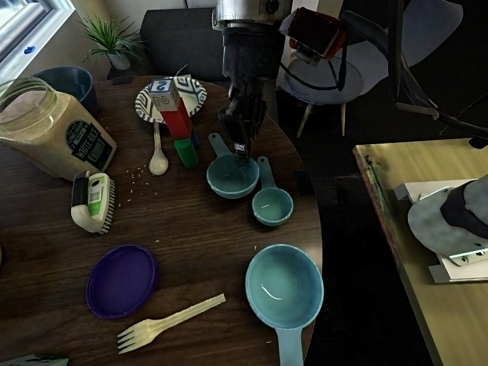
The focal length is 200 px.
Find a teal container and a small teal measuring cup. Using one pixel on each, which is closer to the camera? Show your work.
Teal container: pixel (291, 286), depth: about 27.9 cm
Small teal measuring cup: pixel (274, 211), depth: about 33.1 cm
Depths: 27.9 < 33.1
Closer: teal container
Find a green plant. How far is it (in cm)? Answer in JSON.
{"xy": [106, 42], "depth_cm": 100.5}
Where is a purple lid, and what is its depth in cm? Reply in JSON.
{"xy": [111, 297], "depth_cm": 28.3}
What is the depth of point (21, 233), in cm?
33.7
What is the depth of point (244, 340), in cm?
25.5
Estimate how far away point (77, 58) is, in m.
1.194
